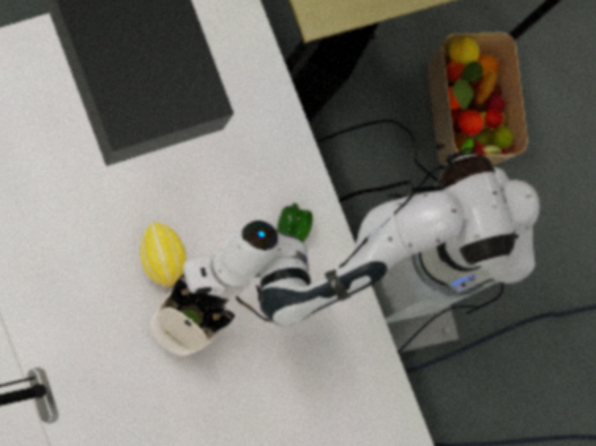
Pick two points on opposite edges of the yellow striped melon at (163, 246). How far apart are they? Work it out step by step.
True size ≈ 13.3 cm
Edges: (163, 223), (163, 285)
Size in the image = 285 − 223 = 62 px
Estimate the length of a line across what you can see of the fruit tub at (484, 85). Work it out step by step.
True size ≈ 25.1 cm
Edges: (432, 104), (521, 93)
Size in the image = √((521 − 432)² + (104 − 93)²) = 90 px
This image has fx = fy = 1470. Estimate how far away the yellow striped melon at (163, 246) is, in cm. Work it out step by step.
Distance = focal length × true size ÷ size in the image = 1470 × 13.3 ÷ 62 = 315.3 cm
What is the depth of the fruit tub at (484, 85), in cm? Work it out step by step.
Distance = focal length × true size ÷ size in the image = 1470 × 25.1 ÷ 90 = 410.0 cm
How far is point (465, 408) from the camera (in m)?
4.146
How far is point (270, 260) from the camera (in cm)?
288.7
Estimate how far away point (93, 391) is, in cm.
315.9
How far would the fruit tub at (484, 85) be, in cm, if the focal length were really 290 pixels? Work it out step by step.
Distance = focal length × true size ÷ size in the image = 290 × 25.1 ÷ 90 = 80.9 cm
